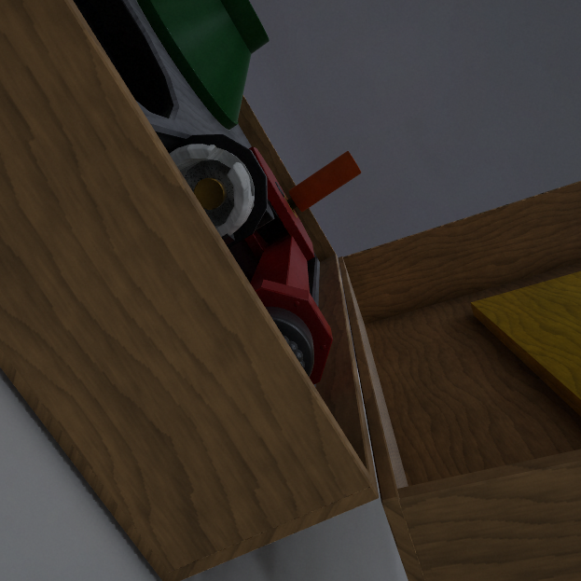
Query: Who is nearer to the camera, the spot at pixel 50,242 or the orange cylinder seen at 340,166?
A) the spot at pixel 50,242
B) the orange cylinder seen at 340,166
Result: A
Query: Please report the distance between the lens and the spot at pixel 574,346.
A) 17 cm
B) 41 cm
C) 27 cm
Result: A
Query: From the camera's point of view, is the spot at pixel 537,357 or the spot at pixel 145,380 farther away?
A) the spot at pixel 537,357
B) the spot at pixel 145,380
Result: A
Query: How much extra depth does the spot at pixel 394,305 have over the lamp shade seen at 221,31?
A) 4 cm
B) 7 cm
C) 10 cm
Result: C
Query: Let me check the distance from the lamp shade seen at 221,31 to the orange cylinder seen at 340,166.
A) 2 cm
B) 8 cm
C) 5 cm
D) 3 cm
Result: B
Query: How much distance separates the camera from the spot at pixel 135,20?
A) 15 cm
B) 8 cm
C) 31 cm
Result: A
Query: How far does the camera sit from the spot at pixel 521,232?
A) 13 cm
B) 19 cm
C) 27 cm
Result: C
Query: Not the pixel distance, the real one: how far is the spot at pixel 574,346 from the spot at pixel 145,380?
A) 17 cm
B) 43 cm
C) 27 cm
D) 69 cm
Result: A
